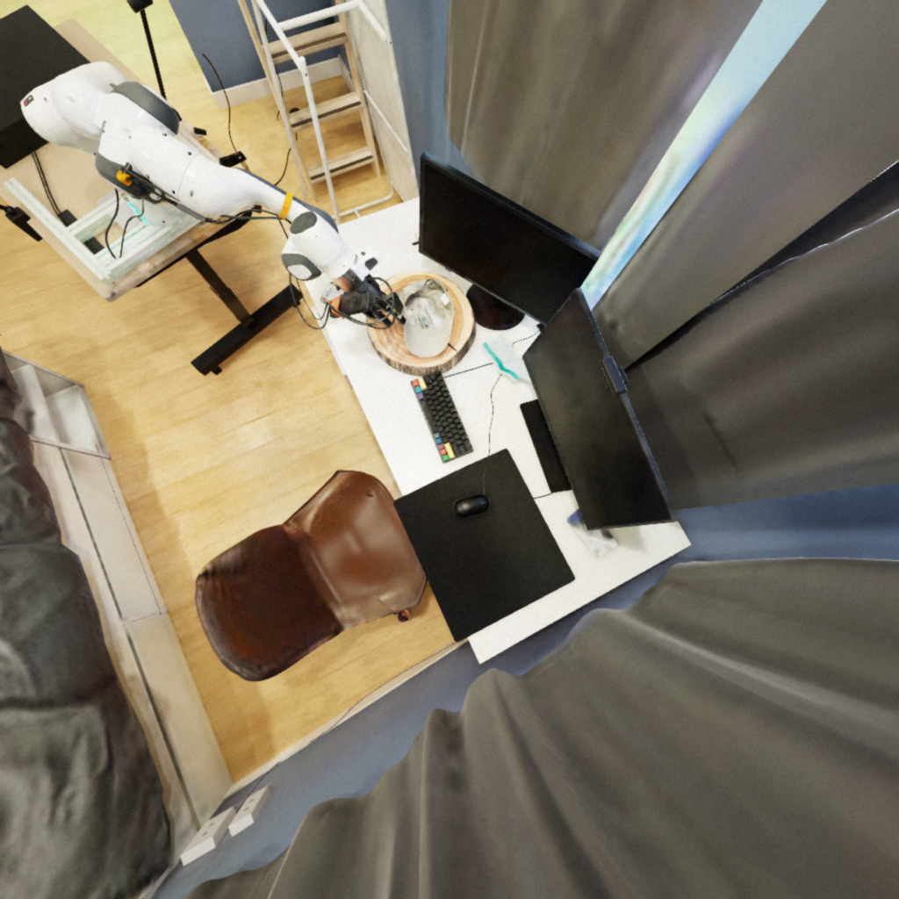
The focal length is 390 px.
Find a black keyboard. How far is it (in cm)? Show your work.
Location: (442, 402)
Endpoints: (425, 375), (458, 458)
Size in pixels = √((458 − 425)² + (458 − 375)²) = 89 px
Real size ≈ 28.6 cm
Distance = focal length × real size ÷ size in pixels = 390 × 28.6 ÷ 89 = 125.3 cm
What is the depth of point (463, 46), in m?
1.075
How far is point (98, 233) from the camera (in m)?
1.306
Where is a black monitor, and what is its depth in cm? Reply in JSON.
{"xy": [486, 255], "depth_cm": 111.1}
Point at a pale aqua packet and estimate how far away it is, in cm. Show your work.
Location: (499, 356)
Endpoints: (491, 339), (521, 382)
Size in pixels = √((521 − 491)² + (382 − 339)²) = 52 px
Real size ≈ 17.8 cm
Distance = focal length × real size ÷ size in pixels = 390 × 17.8 ÷ 52 = 133.5 cm
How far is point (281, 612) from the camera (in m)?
1.190
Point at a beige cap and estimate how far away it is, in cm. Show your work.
Location: (427, 340)
Endpoints: (423, 279), (433, 356)
Size in pixels = √((433 − 423)² + (356 − 279)²) = 78 px
Real size ≈ 25.3 cm
Distance = focal length × real size ÷ size in pixels = 390 × 25.3 ÷ 78 = 126.5 cm
